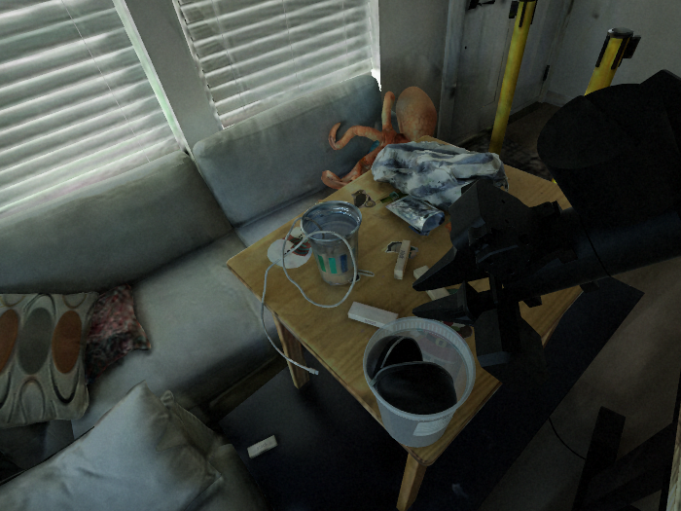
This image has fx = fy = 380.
[INFO] sensor-to-patterned cushion at column 28, row 359 distance: 1053 millimeters
[INFO] depth to the plush octopus at column 417, row 109: 1570 millimeters
[INFO] the striped cloth at column 412, row 163 depth from viewpoint: 798 millimeters
[INFO] farther item, the point at column 592, row 268 vs the point at column 138, row 346: the point at column 138, row 346
[INFO] depth of the point at column 649, row 417: 1329 millimeters
[INFO] Euclidean the plush octopus at column 417, row 109–the striped cloth at column 412, row 163: 886 millimeters
[INFO] depth offset the point at column 601, row 488 relative to the point at column 89, row 469: 144 millimeters
